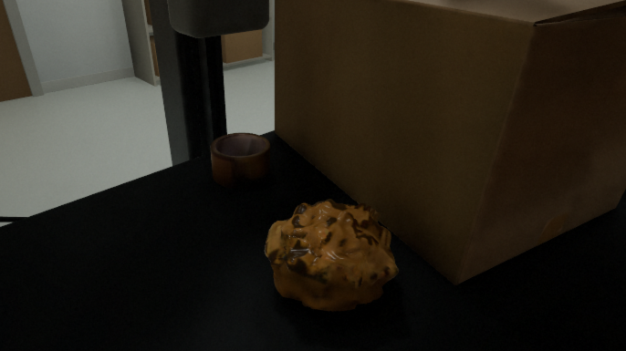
A grasp on the brown packing tape roll located at (239, 150) requires a jaw opening of about 80 mm.
The brown cardboard box located at (501, 125) and the brown packing tape roll located at (239, 150) are 378 mm apart.
The distance from the camera to the brown packing tape roll located at (239, 150) is 602 mm.
